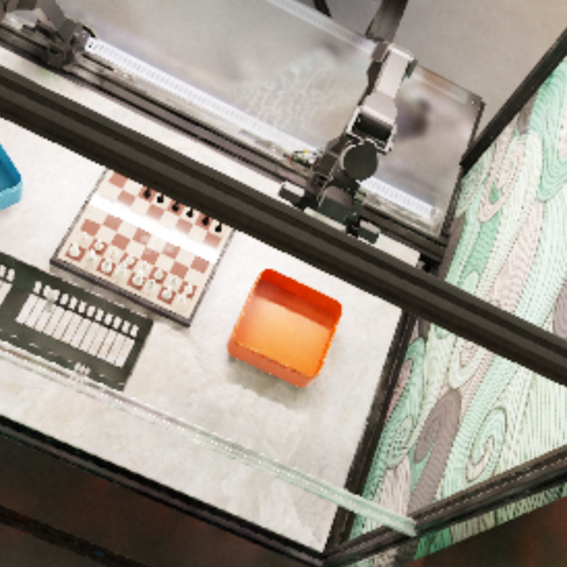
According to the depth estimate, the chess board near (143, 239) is 6 feet from the camera.
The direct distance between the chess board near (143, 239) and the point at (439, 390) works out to 2 feet.
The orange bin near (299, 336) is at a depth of 6 feet.
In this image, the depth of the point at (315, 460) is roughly 6 feet.
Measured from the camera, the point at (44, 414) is 5 feet away.
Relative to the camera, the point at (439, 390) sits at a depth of 5 feet.
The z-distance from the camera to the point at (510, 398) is 4 feet.
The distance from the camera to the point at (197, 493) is 5 feet.
